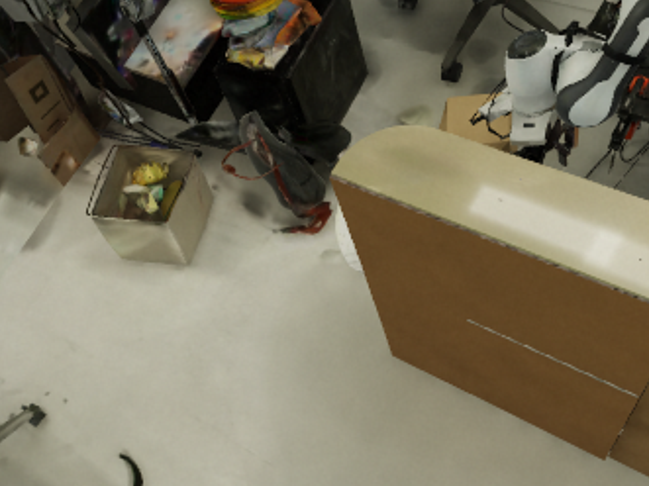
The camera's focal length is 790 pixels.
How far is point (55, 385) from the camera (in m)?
2.647
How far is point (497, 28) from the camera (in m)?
2.665
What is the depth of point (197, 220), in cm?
261.1
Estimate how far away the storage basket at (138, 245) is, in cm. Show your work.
Physical size ≈ 39.8 cm
Edge pixels: (144, 262), (156, 147)
Size in the image = sqrt((156 - 144)^2 + (262 - 147)^2) = 116 px
Distance from the camera = focal length * physical size / size in the image = 790 * 39.8 / 116 = 271.1 cm
